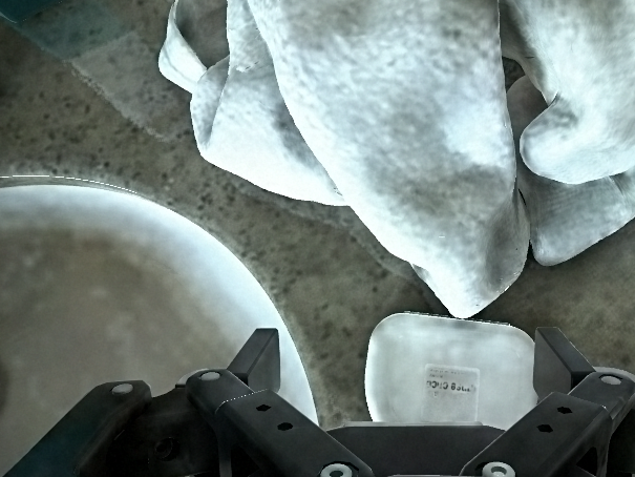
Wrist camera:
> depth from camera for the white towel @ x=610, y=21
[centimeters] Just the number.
16.8
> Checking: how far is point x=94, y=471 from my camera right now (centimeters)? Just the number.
10.8
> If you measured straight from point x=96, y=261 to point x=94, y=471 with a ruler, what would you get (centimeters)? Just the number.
32.7
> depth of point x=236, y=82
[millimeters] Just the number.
217
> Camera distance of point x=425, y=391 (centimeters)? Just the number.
22.9
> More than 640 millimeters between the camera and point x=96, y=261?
No.
